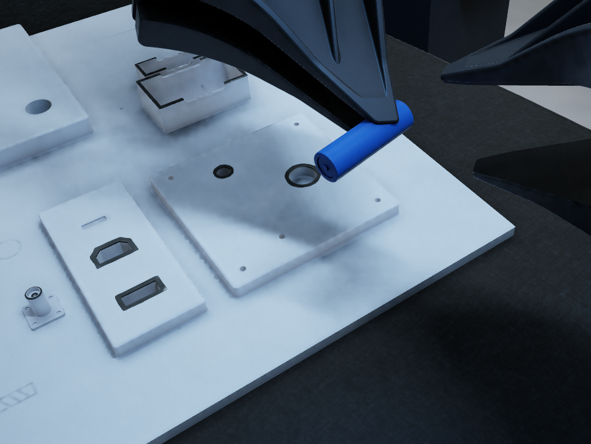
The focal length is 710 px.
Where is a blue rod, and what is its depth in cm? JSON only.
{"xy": [348, 143], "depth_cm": 30.1}
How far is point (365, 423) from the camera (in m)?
0.332
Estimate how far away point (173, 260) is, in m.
0.383
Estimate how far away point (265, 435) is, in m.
0.328
